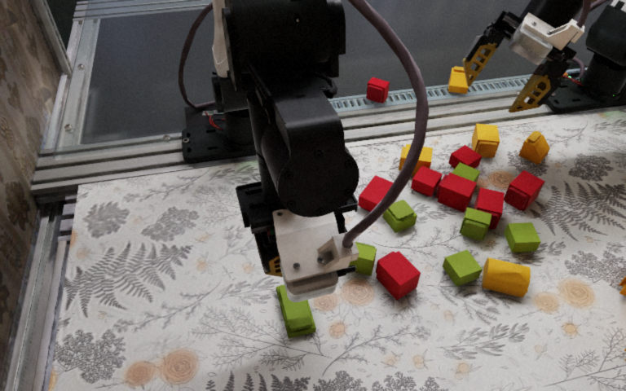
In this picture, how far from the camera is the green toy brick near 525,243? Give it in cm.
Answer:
about 62.2 centimeters
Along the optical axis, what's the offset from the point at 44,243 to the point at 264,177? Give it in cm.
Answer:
about -28.8 centimeters
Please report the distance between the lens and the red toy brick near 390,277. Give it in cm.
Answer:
about 57.9 centimeters
